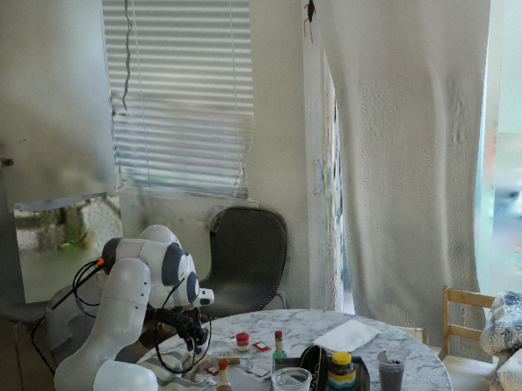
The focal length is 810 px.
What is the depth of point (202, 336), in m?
2.558
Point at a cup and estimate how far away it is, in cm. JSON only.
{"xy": [394, 371], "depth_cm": 242.0}
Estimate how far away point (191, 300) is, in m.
2.423
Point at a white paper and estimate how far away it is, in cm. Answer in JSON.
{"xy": [354, 330], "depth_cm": 286.3}
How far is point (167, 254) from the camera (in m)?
2.021
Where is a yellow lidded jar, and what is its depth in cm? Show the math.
Location: (340, 376)
Edge pixels: (328, 384), (354, 384)
Apparent span = 354 - 328 = 26 px
Real span ~ 7.7 cm
Distance = focal length * real span / apparent span = 810 * 7.7 / 26 = 239.9 cm
